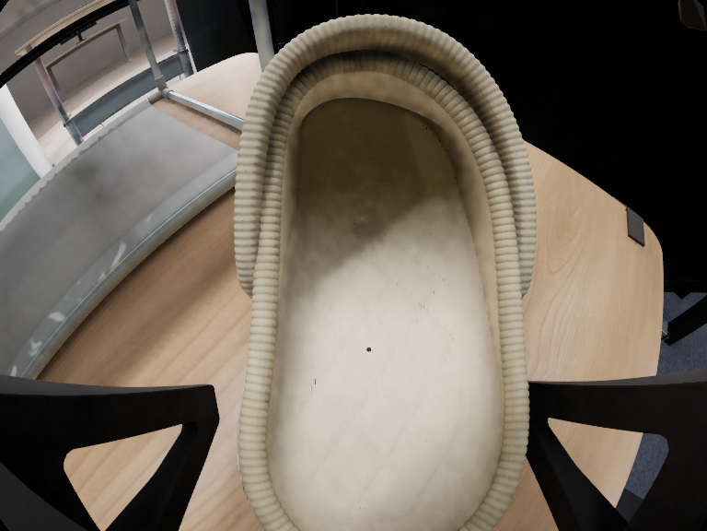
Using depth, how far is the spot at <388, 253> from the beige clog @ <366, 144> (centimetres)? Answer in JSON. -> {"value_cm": 8.8}
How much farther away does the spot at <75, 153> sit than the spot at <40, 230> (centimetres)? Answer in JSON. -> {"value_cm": 5.9}
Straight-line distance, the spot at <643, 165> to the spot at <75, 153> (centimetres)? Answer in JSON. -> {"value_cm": 144.3}
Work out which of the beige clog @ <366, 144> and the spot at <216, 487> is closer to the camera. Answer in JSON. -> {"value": "spot at <216, 487>"}
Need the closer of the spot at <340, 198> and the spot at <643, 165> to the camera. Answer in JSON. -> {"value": "spot at <340, 198>"}
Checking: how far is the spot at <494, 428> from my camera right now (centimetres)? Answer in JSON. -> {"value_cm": 7.0}
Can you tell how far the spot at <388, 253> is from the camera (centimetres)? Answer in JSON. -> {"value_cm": 12.2}
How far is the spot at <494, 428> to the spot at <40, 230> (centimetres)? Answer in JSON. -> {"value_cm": 35.8}
